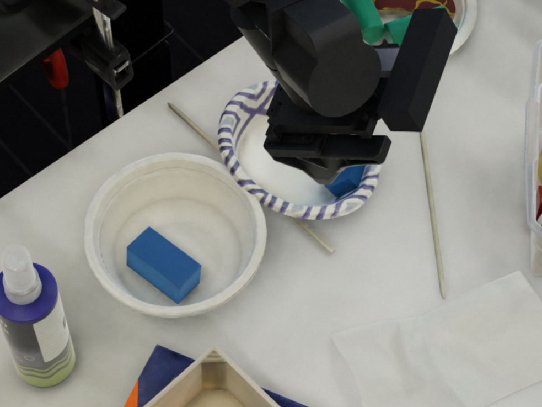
Operator: Taking depth into account, what's the distance between the stick located at (433, 222) and the spray bottle located at (27, 336)?
(a) 80.0 centimeters
(b) 38.8 centimeters
(c) 18.8 centimeters
Robot: (b)
Operator: As seen in the photo, which lies farther from the camera: the spray bottle located at (27, 336) or the stick located at (433, 222)?
(a) the spray bottle
(b) the stick
Robot: (b)
Operator: In this picture, how far from the camera is the spot at pixel (320, 0)?
(a) 63.7 centimeters
(b) 93.7 centimeters
Robot: (b)
